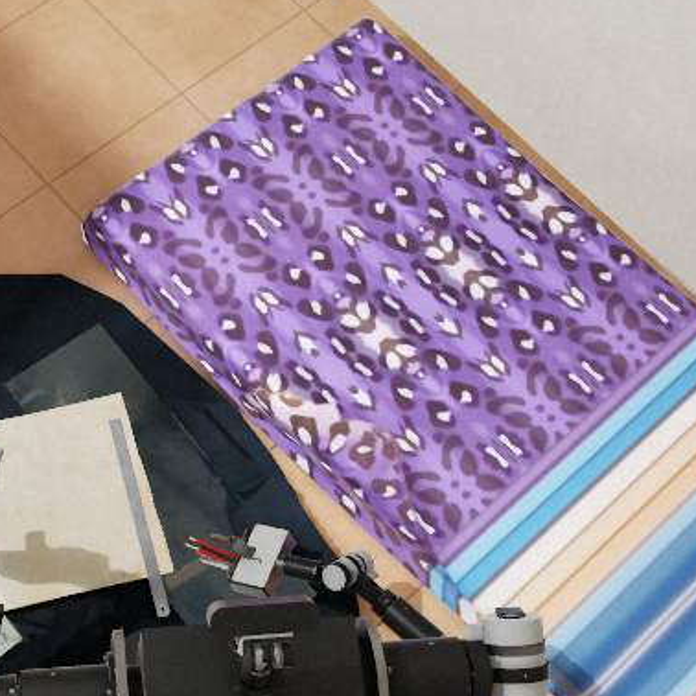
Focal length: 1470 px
From this vantage point, how far off is the silver metal ruler near column 122, row 455? -> 3.08 m
How far is point column 669, row 240 from me, looking through this camera? -> 3.47 m
From this vantage point, how far off is the purple leopard print mattress near column 678, row 468? -> 3.16 m
Is point column 693, row 560 less than 6 m from the camera? (Y/N) -> Y
What's the range from the camera to the black cloth near column 46, row 315? -> 3.20 m
What's the camera depth reading for the clear sheet near column 65, row 382? -> 3.14 m
